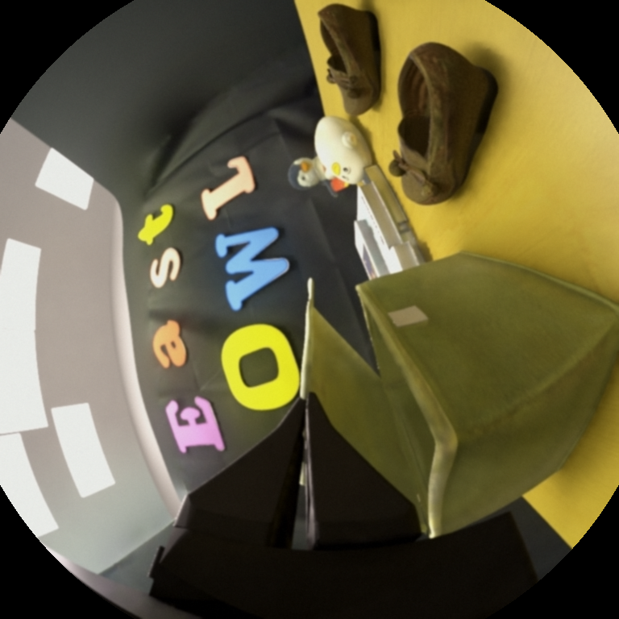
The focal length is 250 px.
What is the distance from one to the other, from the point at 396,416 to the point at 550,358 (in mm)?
269

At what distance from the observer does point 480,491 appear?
101 millimetres

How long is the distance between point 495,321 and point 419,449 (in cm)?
20.8

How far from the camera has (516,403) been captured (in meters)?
0.08

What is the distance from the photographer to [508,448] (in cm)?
8.4

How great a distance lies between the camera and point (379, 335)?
1.147 ft

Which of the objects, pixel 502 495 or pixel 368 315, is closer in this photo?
pixel 502 495

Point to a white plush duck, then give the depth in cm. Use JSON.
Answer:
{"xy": [341, 155], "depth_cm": 49.5}

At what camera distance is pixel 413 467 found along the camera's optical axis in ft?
0.77

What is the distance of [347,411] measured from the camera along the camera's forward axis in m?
0.19

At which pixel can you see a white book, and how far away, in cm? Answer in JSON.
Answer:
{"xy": [373, 204], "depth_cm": 47.9}

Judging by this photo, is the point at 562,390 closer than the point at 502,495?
Yes

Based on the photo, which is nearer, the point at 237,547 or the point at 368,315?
the point at 237,547

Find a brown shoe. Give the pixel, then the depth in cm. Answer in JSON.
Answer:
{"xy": [450, 105], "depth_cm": 11.3}

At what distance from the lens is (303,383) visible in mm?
106

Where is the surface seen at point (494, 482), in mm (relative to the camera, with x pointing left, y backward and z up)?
(-119, -97, -111)

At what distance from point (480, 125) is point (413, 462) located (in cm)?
36.9

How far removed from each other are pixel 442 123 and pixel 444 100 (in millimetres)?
24

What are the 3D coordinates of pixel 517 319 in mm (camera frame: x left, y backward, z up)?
(-142, -125, -7)

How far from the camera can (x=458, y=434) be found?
0.276 feet
